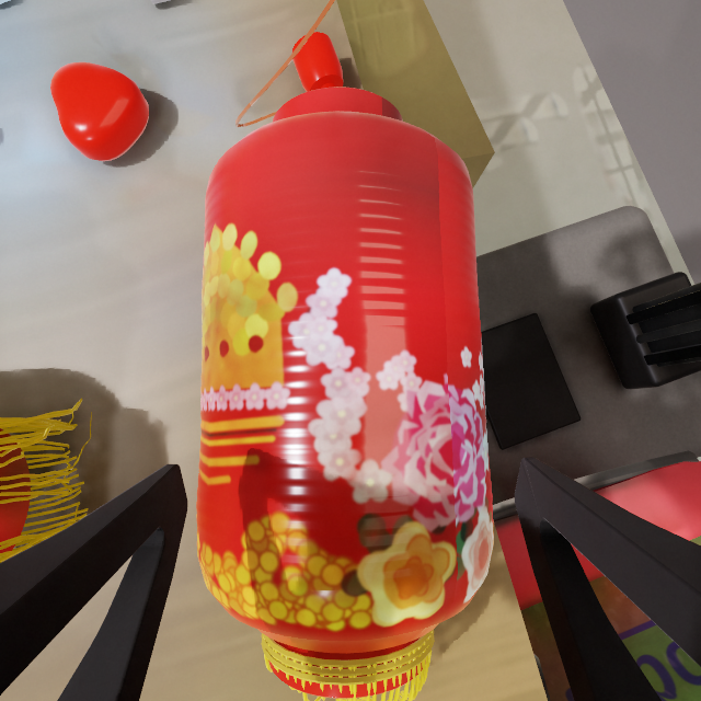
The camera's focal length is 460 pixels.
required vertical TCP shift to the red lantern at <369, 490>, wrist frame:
down 0.010 metres
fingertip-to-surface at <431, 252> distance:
0.073 metres
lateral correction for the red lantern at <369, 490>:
right 0.005 metres
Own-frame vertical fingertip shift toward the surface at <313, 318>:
up
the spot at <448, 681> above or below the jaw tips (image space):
below
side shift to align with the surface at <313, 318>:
left 0.010 metres
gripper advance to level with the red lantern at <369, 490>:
0.007 metres
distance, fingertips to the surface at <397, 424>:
0.023 metres
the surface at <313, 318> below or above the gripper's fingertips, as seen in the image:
above
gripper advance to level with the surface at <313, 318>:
0.034 metres
